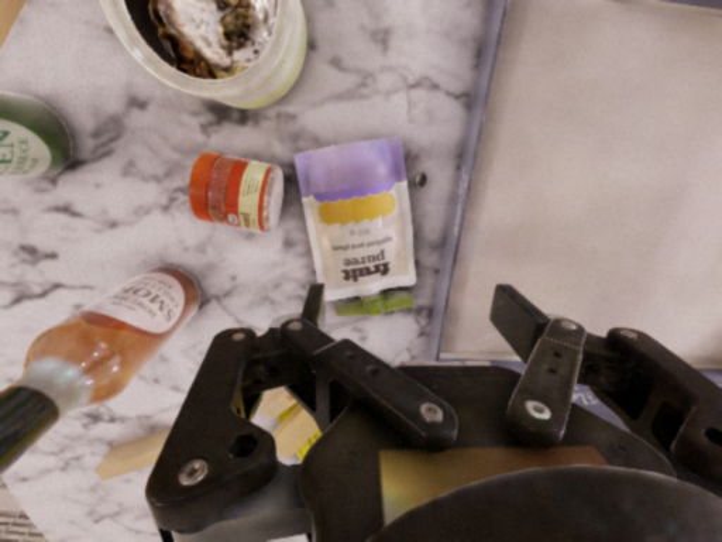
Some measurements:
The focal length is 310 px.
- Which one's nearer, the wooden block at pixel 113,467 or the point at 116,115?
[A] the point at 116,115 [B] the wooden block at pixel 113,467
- A
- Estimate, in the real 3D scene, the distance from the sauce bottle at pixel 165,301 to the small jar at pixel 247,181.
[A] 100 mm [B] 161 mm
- A
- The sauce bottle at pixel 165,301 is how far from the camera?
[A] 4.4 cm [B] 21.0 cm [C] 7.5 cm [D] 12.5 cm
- B
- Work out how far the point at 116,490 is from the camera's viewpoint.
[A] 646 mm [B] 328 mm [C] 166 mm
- B
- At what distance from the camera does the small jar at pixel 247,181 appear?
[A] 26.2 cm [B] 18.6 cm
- B
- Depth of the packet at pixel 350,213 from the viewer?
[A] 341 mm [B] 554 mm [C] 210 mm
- C
